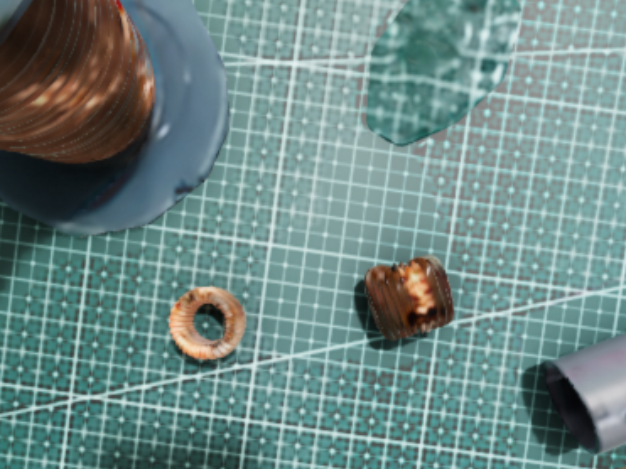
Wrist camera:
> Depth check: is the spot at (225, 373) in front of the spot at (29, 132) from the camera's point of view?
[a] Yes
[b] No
b
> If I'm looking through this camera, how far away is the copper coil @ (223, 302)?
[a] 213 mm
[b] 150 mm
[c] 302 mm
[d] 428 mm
b
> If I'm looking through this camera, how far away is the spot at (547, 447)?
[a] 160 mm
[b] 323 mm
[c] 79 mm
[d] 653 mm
a
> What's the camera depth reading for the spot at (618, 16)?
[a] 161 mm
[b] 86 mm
a
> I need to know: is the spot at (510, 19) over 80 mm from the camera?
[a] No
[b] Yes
b
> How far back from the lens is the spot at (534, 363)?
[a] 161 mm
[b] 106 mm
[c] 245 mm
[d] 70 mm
a
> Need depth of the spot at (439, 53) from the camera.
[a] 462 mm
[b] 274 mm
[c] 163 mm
c
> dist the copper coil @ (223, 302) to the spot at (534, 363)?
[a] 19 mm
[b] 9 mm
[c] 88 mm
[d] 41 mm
c
